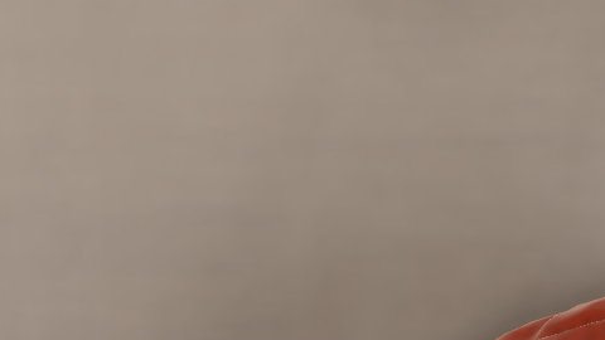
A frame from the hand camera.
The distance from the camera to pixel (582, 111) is 21 cm.
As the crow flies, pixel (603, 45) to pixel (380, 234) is 4 cm.
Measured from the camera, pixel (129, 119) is 20 cm away.
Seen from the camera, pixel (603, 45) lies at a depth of 21 cm.
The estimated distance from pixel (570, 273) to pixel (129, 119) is 6 cm.
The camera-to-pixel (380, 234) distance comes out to 20 cm.
